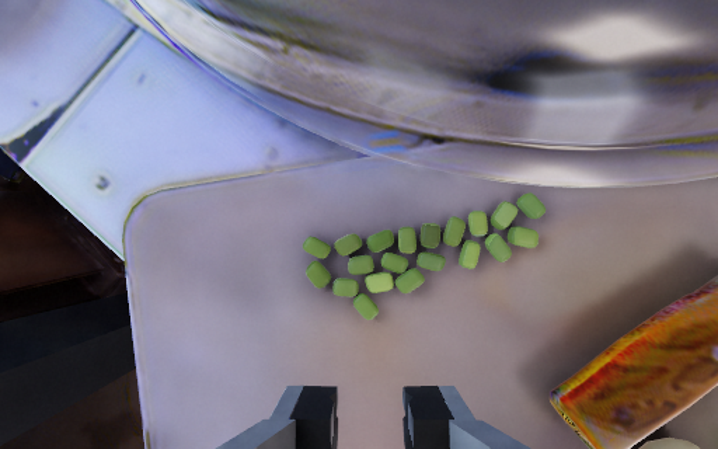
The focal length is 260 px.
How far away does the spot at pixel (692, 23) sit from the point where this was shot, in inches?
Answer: Approx. 3 inches
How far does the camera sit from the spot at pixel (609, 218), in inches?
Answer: Approx. 5 inches
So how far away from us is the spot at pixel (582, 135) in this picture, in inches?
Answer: Approx. 4 inches
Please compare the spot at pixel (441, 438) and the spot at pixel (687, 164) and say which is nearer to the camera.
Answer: The spot at pixel (441, 438)
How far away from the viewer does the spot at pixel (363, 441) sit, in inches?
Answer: Approx. 5 inches
